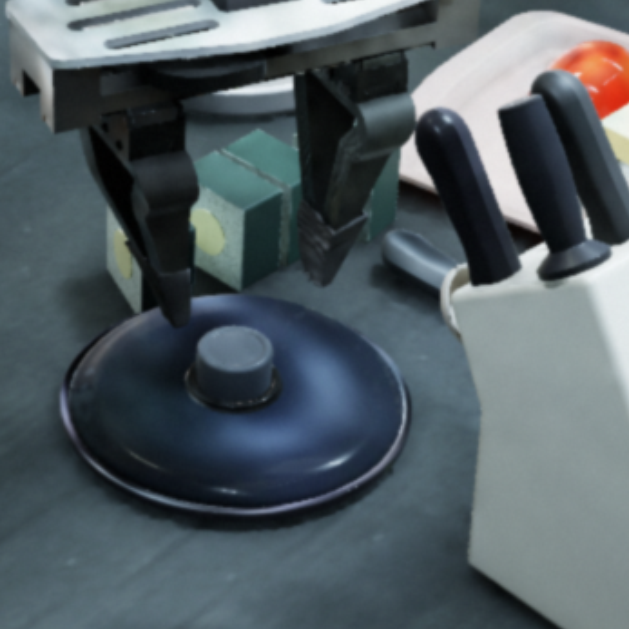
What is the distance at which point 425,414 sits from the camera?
3.279ft

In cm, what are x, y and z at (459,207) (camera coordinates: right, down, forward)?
(4.4, -3.2, 86.2)

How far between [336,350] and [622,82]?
21.0 cm

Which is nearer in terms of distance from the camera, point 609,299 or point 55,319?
point 609,299

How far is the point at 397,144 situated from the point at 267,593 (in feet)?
0.50

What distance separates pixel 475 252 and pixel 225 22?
0.350 ft

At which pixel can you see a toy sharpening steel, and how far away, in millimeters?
(546, 162), 835 millimeters

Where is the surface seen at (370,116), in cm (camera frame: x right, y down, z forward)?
(1.8, -6.4, 92.1)

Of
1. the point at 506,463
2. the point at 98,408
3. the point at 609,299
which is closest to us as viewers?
the point at 609,299

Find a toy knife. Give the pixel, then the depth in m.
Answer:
[435, 147], 0.858 m

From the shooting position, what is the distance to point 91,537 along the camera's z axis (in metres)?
0.94

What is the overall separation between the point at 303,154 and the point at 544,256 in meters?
0.12

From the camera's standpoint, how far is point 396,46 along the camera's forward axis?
36.21 inches

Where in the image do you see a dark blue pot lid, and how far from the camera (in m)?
(247,387), 0.969 m

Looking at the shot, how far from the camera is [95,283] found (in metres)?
1.05

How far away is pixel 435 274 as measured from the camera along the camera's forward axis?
1045mm

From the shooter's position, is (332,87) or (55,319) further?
(55,319)

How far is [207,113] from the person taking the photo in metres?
1.15

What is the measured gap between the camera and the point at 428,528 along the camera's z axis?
94.9cm

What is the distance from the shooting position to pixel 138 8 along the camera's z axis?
0.89 meters
